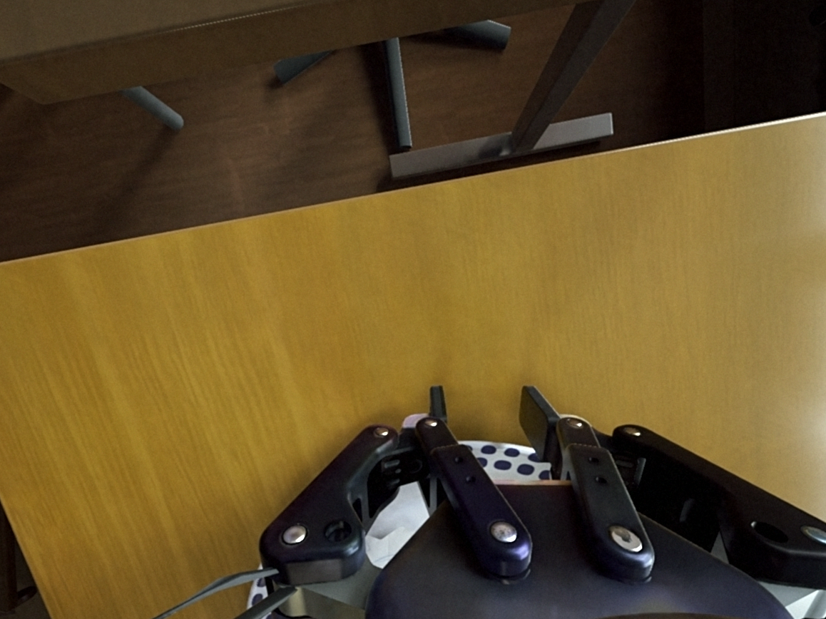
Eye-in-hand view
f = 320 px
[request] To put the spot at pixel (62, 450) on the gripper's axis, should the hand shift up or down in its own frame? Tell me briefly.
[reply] It's down.
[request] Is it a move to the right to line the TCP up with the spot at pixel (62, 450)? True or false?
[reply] False.
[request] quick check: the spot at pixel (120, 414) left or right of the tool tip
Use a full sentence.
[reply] In this image, the spot at pixel (120, 414) sits on the gripper's left.
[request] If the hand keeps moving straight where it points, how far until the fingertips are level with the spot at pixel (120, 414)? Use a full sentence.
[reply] The along-axis distance from the fingertips to the spot at pixel (120, 414) works out to 9mm.
